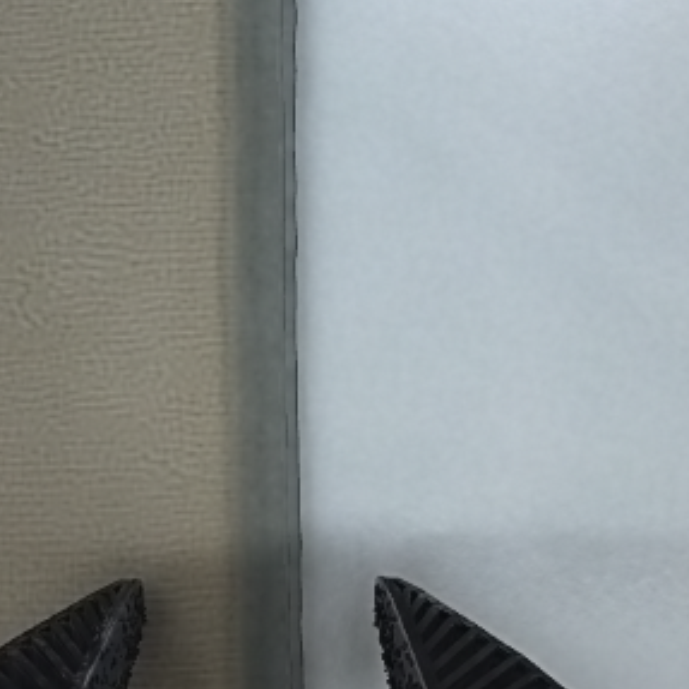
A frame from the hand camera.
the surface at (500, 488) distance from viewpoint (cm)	14.2
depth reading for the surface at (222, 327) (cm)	13.5
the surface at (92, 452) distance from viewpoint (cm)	13.1
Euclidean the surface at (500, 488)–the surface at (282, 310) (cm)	5.8
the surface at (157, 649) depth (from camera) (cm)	13.0
